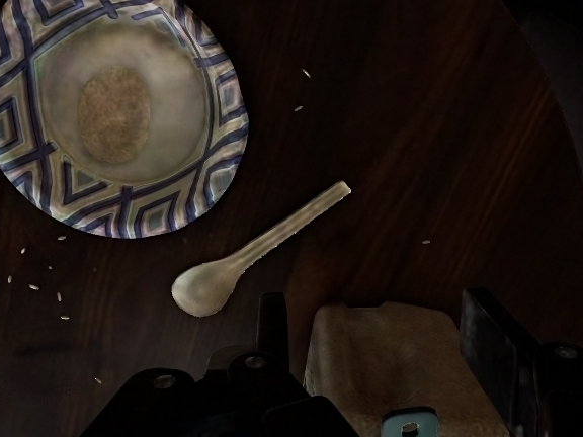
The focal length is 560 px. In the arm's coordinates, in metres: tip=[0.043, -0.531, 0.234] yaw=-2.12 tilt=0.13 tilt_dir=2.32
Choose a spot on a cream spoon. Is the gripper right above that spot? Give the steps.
Cream spoon: pixel (218, 282)
Going straight down, the gripper lands at: (328, 142)
Gap right in the picture ≈ -0.075 m
Gap up in the picture ≈ -0.098 m
Picture right, in the arm's axes = (cos(yaw), sin(yaw)) = (cos(-2.12), sin(-2.12)) = (-0.522, -0.853)
Picture up, in the arm's axes = (-sin(yaw), cos(yaw)) = (0.853, -0.522)
Move = gap right · picture right + gap up · picture up = -0.075 · (-0.522, -0.853) + (-0.098) · (0.853, -0.522) = (-0.044, 0.115) m
Goal = tip + move = (0.043, -0.531) + (-0.044, 0.115) = (-0.001, -0.416) m
Length of the move = √((-0.044)² + 0.115²) = 0.123 m
Lined up (within 0.02 m)? 0.123 ≥ 0.02, so no
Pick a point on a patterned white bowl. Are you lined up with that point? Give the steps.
Patterned white bowl: pixel (26, 63)
Going straight down, the gripper lands at: (328, 142)
Gap right in the picture ≈ -0.171 m
Gap up in the picture ≈ 0.054 m
Picture right, in the arm's axes = (cos(yaw), sin(yaw)) = (cos(-2.12), sin(-2.12)) = (-0.522, -0.853)
Picture up, in the arm's axes = (-sin(yaw), cos(yaw)) = (0.853, -0.522)
Move = gap right · picture right + gap up · picture up = -0.171 · (-0.522, -0.853) + 0.054 · (0.853, -0.522) = (0.135, 0.118) m
Goal = tip + move = (0.043, -0.531) + (0.135, 0.118) = (0.178, -0.413) m
Length of the move = √(0.135² + 0.118²) = 0.179 m
Lined up (within 0.02 m)? 0.179 ≥ 0.02, so no
